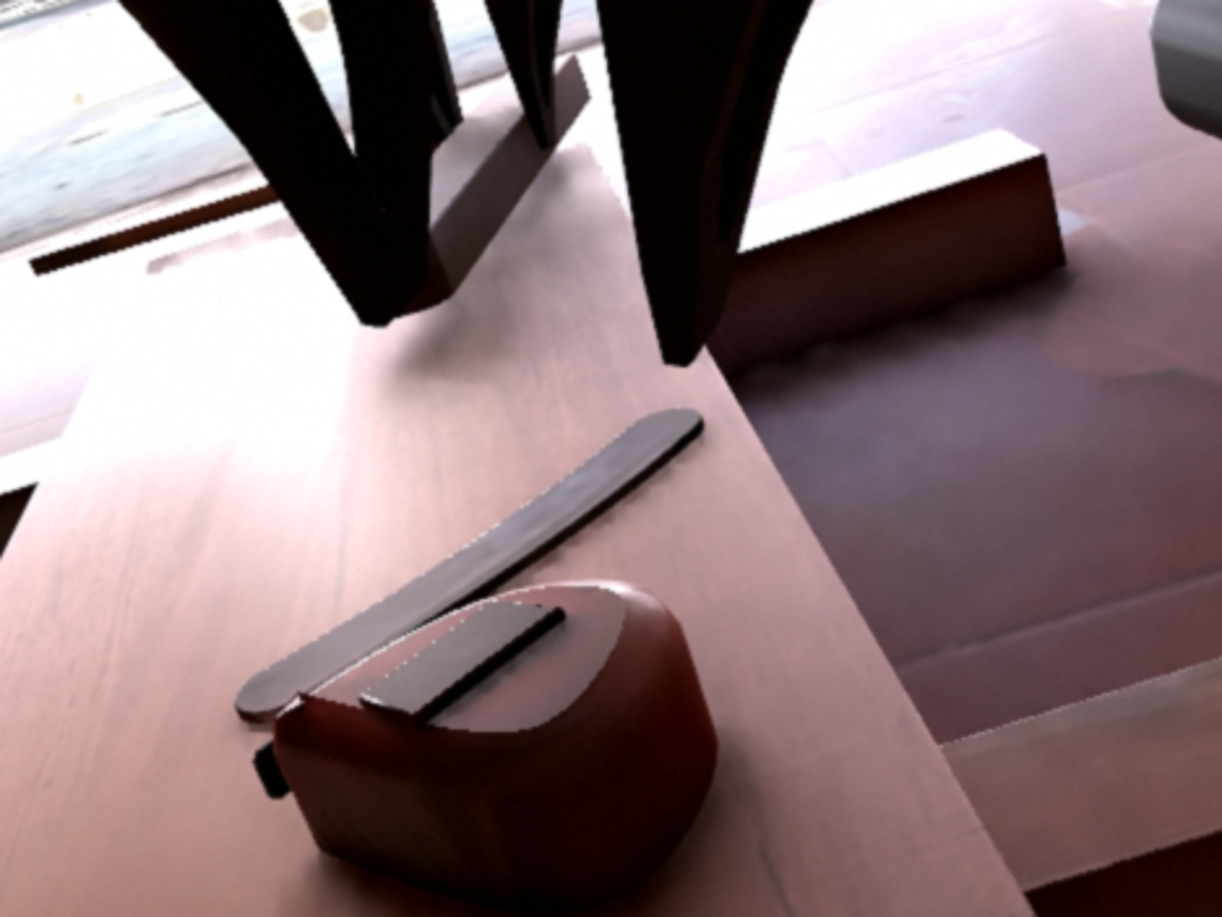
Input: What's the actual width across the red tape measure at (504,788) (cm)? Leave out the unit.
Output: 7.4
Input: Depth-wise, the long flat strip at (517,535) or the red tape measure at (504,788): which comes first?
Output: red tape measure
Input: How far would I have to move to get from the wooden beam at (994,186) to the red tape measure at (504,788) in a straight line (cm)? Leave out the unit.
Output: 52.9
